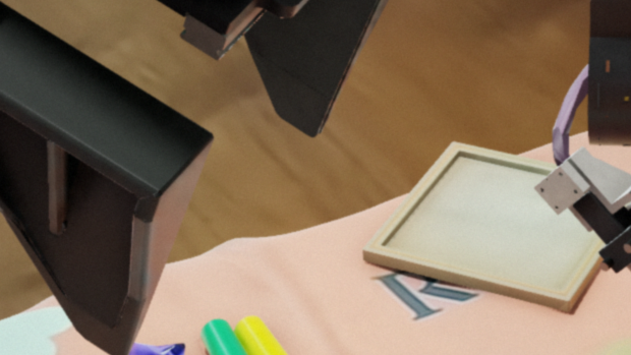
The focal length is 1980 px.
Of the two, the spot at pixel <492, 289> and the spot at pixel <212, 125>, which one is farther back? -> the spot at pixel <212, 125>
Now determine: the spot at pixel <128, 201> or the spot at pixel <496, 3>, which is farther from the camera? -> the spot at pixel <496, 3>
Estimate how far from the lens the spot at pixel <421, 48> is. -> 6.7 ft
How far is the spot at pixel <314, 206> from me, looking through this camera? -> 5.9 ft
Does the spot at pixel <473, 128> lie beyond 4 ft of the camera? Yes or no? -> yes
If you stretched a string from the spot at pixel <314, 206> straight to the spot at pixel <421, 48>, how long would it be? -> 1.0 ft
How far is the spot at pixel <492, 289> from the spot at pixel <496, 3>? -> 4.0 ft
